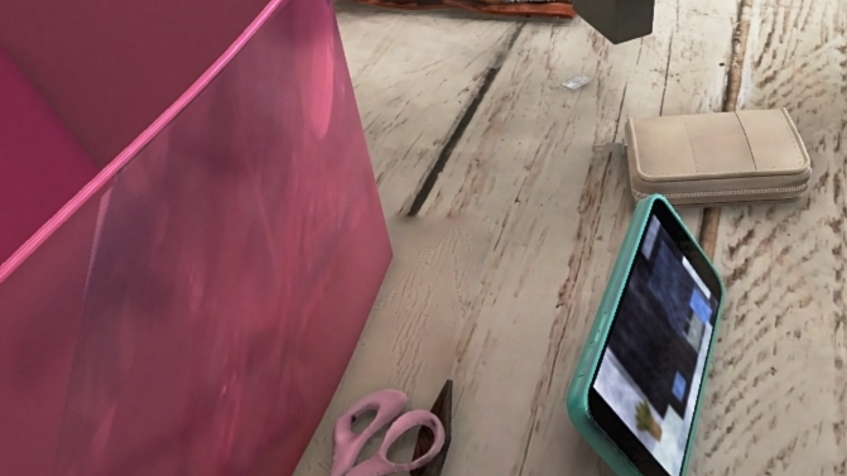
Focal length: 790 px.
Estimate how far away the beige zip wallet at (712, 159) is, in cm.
50.8
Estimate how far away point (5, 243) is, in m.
0.49
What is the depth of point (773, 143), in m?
0.53
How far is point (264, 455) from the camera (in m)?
0.38
